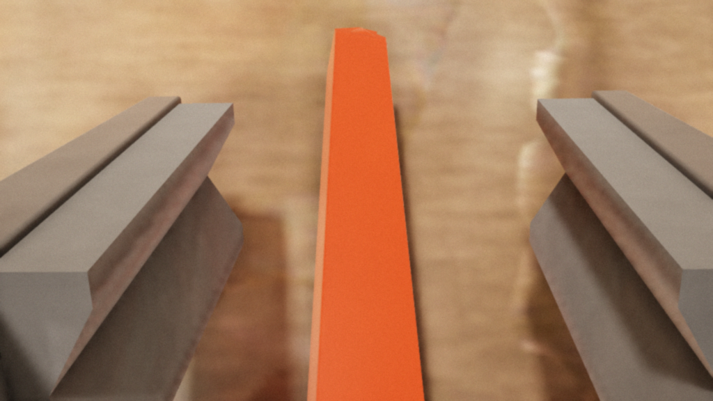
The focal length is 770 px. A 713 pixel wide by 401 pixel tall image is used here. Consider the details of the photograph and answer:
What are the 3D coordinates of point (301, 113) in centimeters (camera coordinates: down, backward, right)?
(-1.6, -14.4, -1.0)

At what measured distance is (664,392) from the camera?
6.4 centimetres

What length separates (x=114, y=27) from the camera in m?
0.14

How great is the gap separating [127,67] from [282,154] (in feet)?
0.11

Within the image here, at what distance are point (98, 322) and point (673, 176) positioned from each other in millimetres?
54

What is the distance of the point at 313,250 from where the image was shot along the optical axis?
0.442ft

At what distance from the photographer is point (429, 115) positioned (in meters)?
0.15

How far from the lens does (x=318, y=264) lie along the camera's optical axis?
121 millimetres

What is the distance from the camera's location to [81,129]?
137 mm

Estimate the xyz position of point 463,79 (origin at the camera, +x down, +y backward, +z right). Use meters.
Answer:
(-0.024, -0.152, 0.021)

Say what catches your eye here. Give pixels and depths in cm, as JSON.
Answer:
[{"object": "orange clamp", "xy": [347, 347], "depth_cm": 10.7}]

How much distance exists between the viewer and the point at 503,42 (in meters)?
0.16

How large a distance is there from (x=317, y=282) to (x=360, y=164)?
20mm

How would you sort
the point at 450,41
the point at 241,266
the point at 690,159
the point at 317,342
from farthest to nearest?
1. the point at 450,41
2. the point at 241,266
3. the point at 317,342
4. the point at 690,159

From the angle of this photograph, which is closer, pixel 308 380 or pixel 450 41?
pixel 308 380

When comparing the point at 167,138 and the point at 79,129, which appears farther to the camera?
the point at 79,129

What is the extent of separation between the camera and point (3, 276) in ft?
0.18
